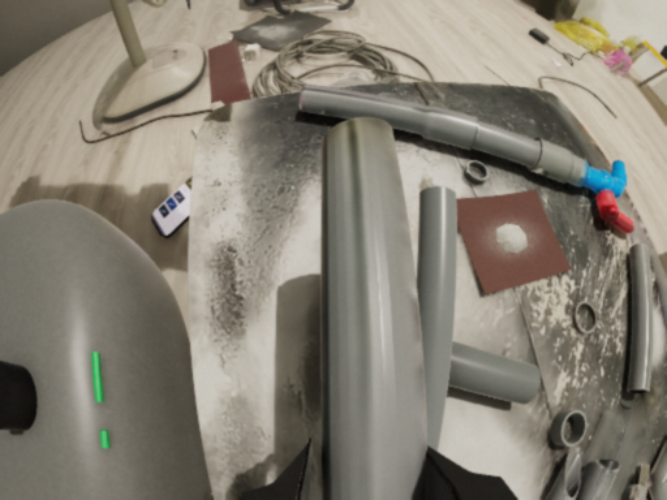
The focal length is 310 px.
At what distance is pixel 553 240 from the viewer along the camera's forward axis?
0.709 ft

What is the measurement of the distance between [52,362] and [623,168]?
0.580m

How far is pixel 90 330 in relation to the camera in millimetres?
202

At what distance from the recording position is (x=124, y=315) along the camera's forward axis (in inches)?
9.48

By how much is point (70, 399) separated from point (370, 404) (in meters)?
0.253

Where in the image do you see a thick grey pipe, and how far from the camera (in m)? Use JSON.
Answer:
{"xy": [373, 271], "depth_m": 0.080}

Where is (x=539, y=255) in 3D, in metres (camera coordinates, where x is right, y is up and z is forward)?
(0.165, -0.005, 0.211)

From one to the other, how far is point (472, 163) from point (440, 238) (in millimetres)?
130

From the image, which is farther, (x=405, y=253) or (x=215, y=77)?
(x=215, y=77)

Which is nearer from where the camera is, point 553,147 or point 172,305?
point 553,147

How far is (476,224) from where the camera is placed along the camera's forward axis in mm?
222

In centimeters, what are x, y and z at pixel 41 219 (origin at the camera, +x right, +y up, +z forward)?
(-32.3, 3.4, 23.5)

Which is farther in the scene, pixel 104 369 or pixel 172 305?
pixel 172 305

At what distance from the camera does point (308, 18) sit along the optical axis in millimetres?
869

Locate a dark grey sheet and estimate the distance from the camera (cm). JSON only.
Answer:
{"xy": [267, 37], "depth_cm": 81.8}

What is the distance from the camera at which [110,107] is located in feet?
2.113

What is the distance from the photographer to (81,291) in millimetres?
213

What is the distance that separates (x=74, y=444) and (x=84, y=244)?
0.619ft

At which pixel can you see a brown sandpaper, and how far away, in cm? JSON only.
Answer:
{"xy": [543, 254], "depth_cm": 21.2}

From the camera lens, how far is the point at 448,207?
157 millimetres
